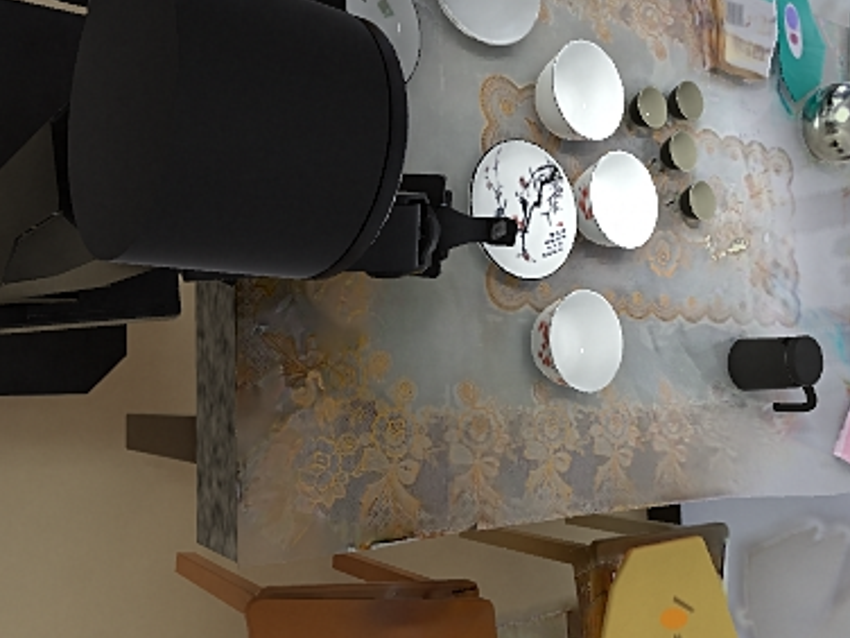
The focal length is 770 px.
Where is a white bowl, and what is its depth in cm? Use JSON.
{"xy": [604, 209], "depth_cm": 109.0}
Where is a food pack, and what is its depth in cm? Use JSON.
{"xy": [735, 46], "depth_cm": 121.4}
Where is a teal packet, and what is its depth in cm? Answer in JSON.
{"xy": [799, 41], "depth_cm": 134.0}
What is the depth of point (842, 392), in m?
1.389
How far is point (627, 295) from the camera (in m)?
1.117
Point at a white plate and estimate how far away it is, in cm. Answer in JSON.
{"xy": [509, 170], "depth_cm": 100.4}
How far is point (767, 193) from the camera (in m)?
1.309
